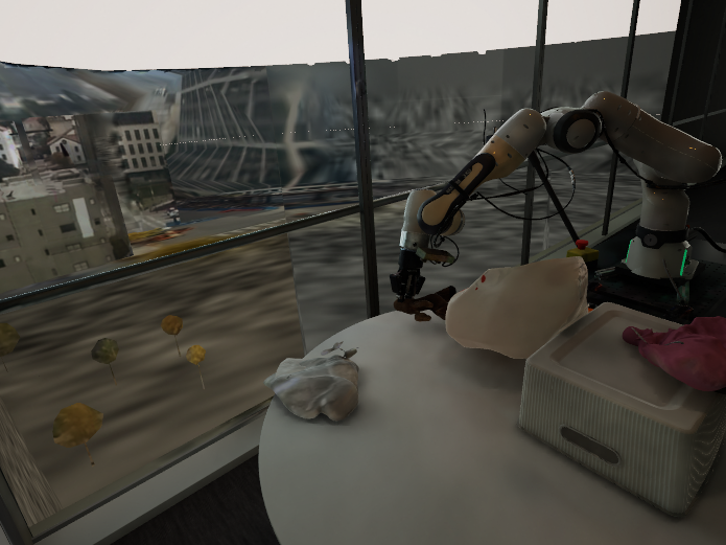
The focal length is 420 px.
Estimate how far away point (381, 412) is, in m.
0.93
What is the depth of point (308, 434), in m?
0.89
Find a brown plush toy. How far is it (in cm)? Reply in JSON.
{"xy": [432, 303], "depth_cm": 123.3}
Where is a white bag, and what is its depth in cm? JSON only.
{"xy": [549, 289], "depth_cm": 87.1}
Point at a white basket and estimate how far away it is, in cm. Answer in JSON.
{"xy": [570, 380], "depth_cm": 75.1}
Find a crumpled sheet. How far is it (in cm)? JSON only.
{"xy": [306, 392], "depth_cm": 96.6}
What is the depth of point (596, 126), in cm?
103.6
